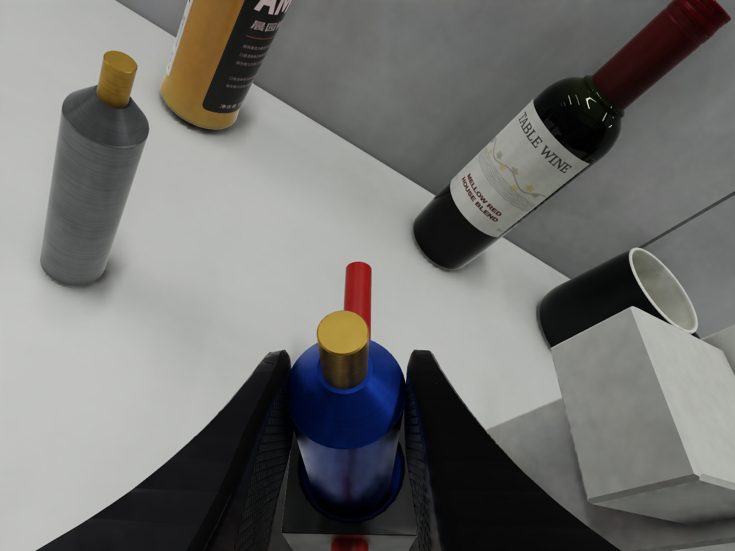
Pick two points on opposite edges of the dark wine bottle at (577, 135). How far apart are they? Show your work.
True size ≈ 5.9 cm
Edge pixels: (537, 94), (601, 159)
Apparent size = √((601 − 537)² + (159 − 94)²) = 91 px
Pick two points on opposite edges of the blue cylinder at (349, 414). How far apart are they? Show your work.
True size ≈ 2.6 cm
Edge pixels: (286, 403), (400, 424)
Apparent size = √((400 − 286)² + (424 − 403)²) = 116 px
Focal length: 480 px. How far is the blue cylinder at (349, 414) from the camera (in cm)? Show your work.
Distance from the camera = focal length × true size / apparent size = 480 × 2.6 / 116 = 10.8 cm
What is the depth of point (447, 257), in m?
0.39
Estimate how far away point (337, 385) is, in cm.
10.0
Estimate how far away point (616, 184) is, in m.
0.43
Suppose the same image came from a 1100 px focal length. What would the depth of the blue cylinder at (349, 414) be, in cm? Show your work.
Distance from the camera = focal length × true size / apparent size = 1100 × 2.6 / 116 = 24.7 cm
